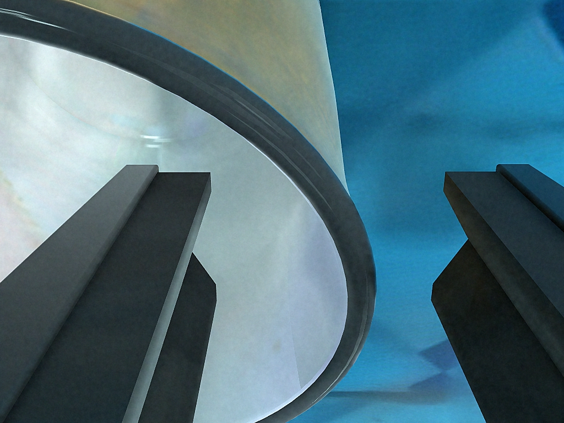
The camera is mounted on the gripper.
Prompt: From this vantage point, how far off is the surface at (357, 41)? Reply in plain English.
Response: The surface at (357, 41) sits about 13.7 centimeters away.

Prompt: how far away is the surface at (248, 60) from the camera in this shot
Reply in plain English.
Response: Somewhere near 5.9 centimeters.

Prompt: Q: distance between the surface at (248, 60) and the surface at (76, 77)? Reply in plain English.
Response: Roughly 9.1 centimeters.

